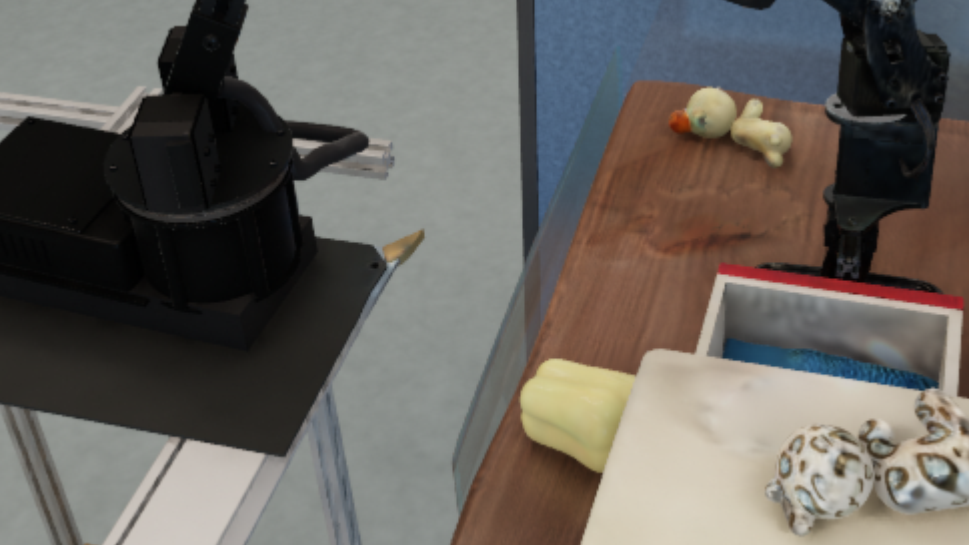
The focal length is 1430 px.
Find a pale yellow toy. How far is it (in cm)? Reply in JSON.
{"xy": [705, 109], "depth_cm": 91.4}
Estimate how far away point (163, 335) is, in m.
0.791
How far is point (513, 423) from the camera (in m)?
0.738
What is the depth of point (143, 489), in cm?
71.0
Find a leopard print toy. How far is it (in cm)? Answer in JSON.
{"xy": [965, 477], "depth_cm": 53.6}
